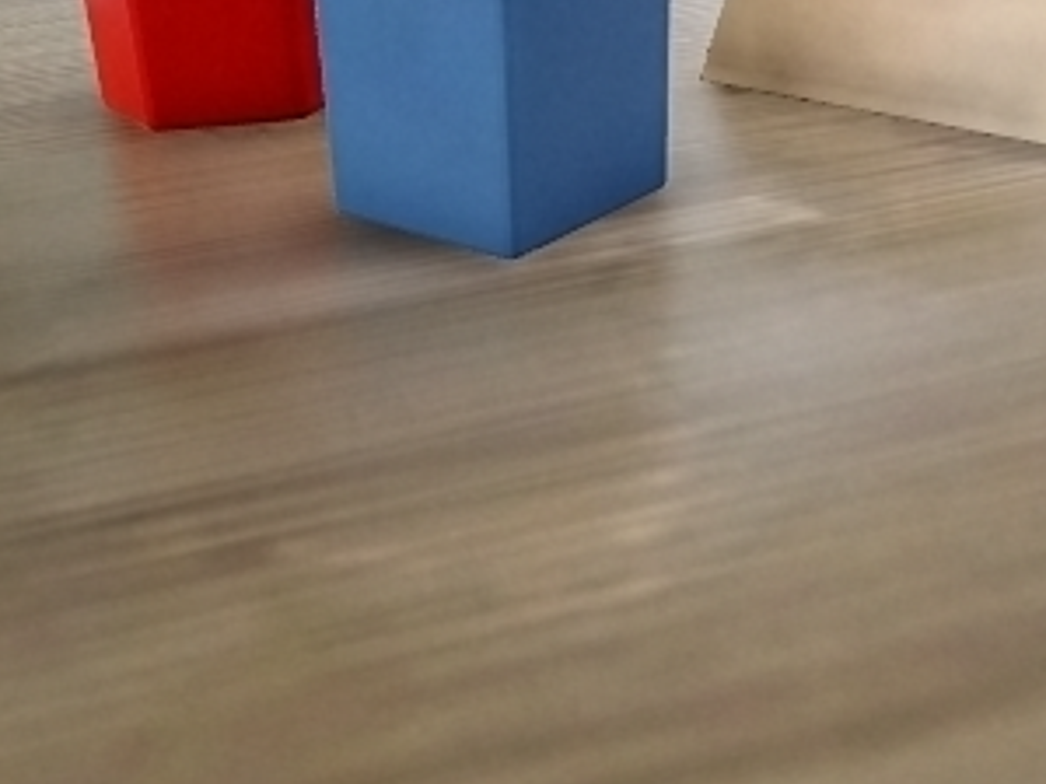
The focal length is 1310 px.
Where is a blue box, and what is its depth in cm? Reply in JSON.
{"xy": [523, 43], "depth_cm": 13.1}
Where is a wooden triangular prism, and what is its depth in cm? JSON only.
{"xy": [1016, 57], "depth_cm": 16.2}
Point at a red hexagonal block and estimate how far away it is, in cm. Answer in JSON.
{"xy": [190, 36], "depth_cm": 18.9}
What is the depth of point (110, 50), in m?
0.200
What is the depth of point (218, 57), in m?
0.190
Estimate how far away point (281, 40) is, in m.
0.189
